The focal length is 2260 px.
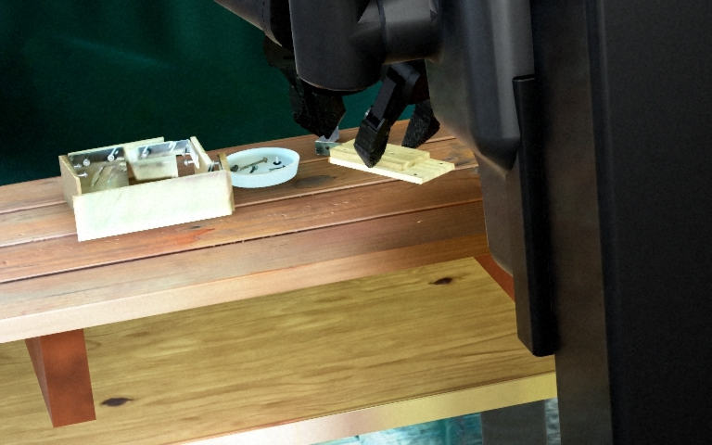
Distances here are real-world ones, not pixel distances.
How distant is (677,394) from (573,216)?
190 millimetres

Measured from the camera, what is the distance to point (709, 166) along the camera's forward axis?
2028 mm

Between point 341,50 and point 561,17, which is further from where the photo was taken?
point 341,50

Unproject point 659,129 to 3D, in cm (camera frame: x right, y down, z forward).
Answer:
(26.9, -8.2, 200.3)

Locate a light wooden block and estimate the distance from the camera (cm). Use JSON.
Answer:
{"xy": [392, 158], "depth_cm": 271.4}

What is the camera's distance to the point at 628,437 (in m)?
2.09

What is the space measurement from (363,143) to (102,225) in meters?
0.33

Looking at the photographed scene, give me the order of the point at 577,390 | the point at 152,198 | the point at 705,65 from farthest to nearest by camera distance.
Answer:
the point at 152,198
the point at 577,390
the point at 705,65

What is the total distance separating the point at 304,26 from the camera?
2211 mm

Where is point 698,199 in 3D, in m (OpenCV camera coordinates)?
(0.308, -0.020, 2.035)

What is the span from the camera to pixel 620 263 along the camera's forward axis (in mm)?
2035

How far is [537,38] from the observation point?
83.13 inches

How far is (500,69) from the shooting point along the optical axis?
2144 mm

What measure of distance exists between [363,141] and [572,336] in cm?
57.2

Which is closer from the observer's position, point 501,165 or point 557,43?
point 557,43

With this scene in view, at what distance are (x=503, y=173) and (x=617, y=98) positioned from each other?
0.26m

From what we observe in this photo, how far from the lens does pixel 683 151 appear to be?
2.02 metres

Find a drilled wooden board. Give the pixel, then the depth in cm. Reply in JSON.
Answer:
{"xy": [409, 174], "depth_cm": 267.8}

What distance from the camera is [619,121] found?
78.38 inches
